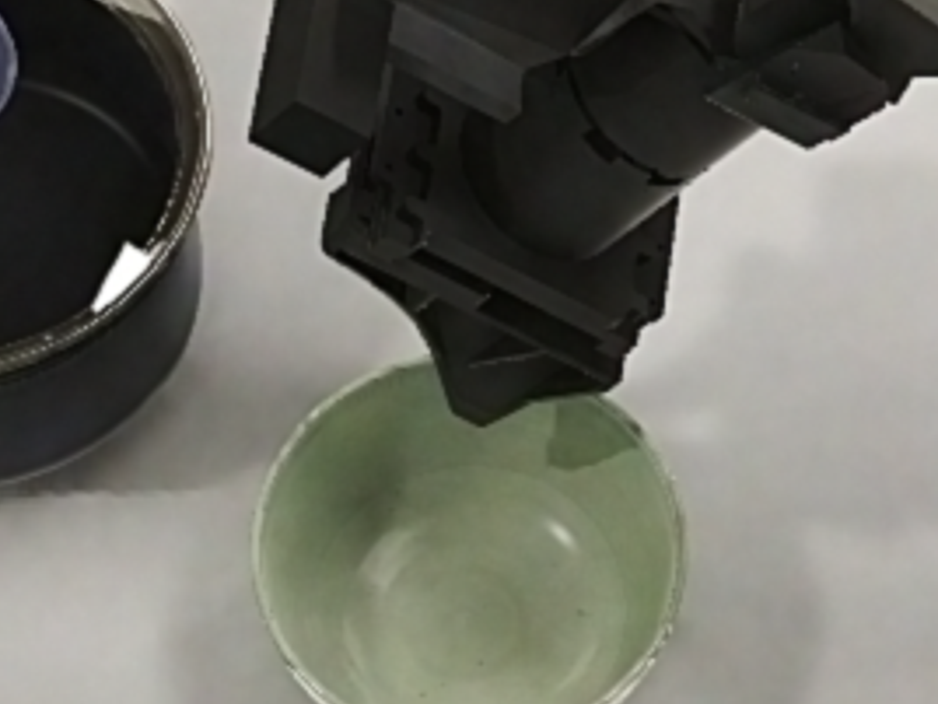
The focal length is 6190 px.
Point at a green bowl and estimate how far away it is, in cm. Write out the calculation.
Pixel: (439, 565)
Edges: (252, 519), (675, 613)
Size in the image = √((675 − 252)² + (613 − 519)²) = 433 px
Physical size ≈ 13.0 cm
Depth = focal length × physical size ÷ size in the image = 6190 × 13.0 ÷ 433 = 185.8 cm
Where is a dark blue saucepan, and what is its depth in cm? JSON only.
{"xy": [117, 362], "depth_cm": 188.3}
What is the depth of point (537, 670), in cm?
188.1
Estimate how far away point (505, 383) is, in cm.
183.9
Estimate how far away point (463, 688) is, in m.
1.88
